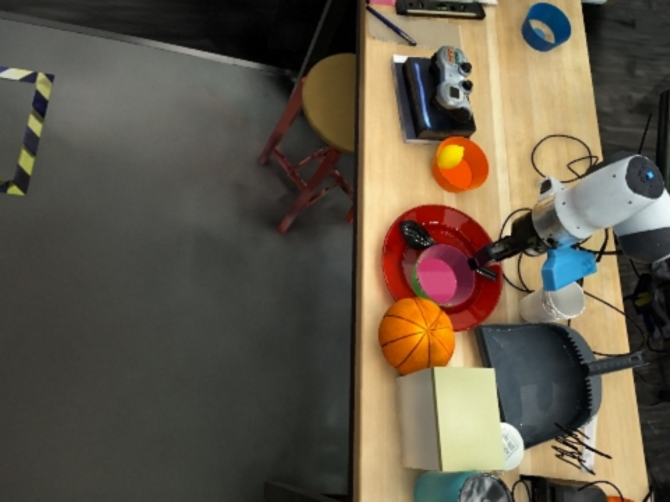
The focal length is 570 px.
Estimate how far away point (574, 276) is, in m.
0.946
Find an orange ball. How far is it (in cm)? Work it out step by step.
Location: (413, 340)
Opposite edges: (379, 342), (451, 326)
Size in pixels = sqrt((451 - 379)^2 + (342 - 326)^2) = 74 px
Physical size ≈ 12.8 cm
Distance = focal length * physical size / size in pixels = 570 * 12.8 / 74 = 98.6 cm
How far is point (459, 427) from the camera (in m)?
0.885
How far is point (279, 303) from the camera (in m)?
2.036
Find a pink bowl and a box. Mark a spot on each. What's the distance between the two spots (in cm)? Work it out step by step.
Pink bowl: pixel (450, 287), depth ≈ 112.0 cm
Box: pixel (440, 407), depth ≈ 88.6 cm
Gap across the image ≈ 18.2 cm
Depth gap = 112.0 - 88.6 = 23.4 cm
Straight-line distance = sqrt(gap across the image^2 + depth gap^2) = sqrt(18.2^2 + 23.4^2) = 29.6 cm
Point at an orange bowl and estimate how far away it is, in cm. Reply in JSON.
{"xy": [469, 180], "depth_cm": 122.8}
